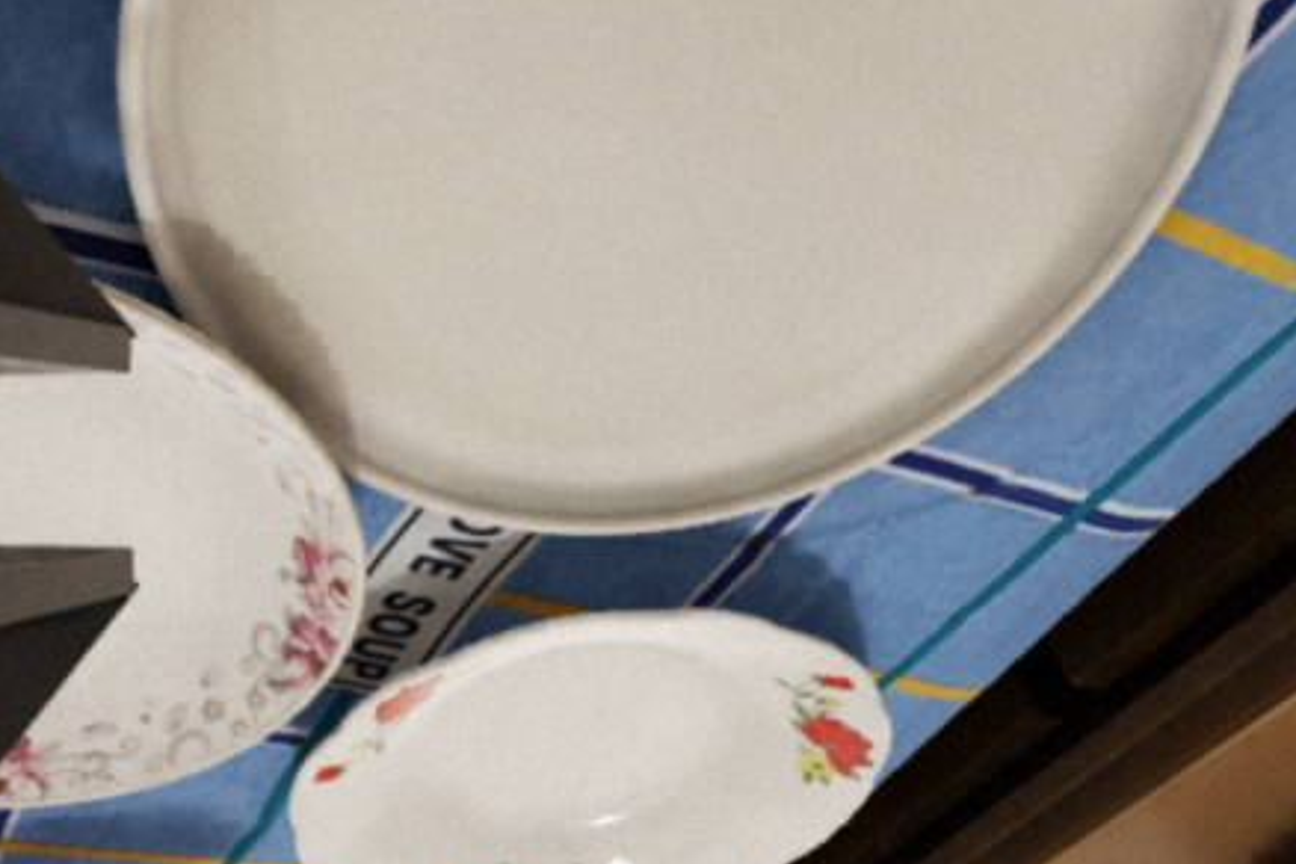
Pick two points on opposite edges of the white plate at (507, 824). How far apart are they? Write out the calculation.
Real span ~ 17.8 cm
Edges: (290, 822), (890, 722)
Span in pixels = sqrt((890 - 290)**2 + (822 - 722)**2) = 608 px
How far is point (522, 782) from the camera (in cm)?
39.1
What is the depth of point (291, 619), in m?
0.288
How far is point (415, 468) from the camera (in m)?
0.283
